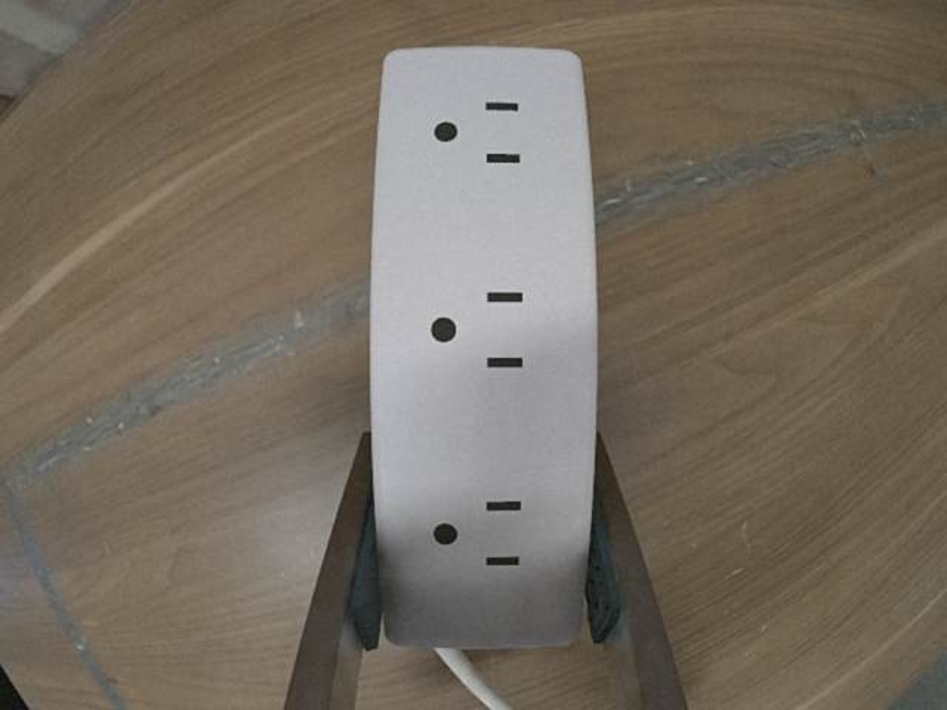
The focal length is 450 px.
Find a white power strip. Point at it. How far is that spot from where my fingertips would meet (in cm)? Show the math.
Where the fingertips would meet: at (481, 460), depth ≈ 12.4 cm
White power strip: at (518, 195), depth ≈ 8.8 cm
Forward = object depth − fingertip depth = 8.8 − 12.4 = -3.6 cm
Right of the fingertips ≈ 0.7 cm
Down from the fingertips ≈ -6.1 cm
Total distance = √(forward² + right² + down²) = √((-3.6)² + 0.7² + (-6.1)²) = 7.1 cm
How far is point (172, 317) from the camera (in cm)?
18.6
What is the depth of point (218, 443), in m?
0.187
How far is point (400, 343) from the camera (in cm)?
8.9
